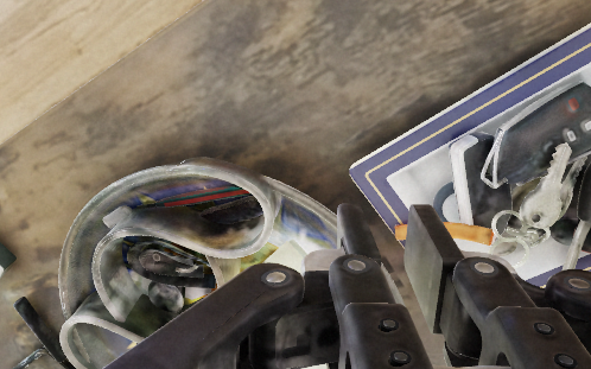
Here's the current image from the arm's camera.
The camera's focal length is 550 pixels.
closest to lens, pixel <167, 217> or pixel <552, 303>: pixel <552, 303>
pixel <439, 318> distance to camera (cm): 13.9
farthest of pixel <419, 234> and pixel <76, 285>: pixel <76, 285>
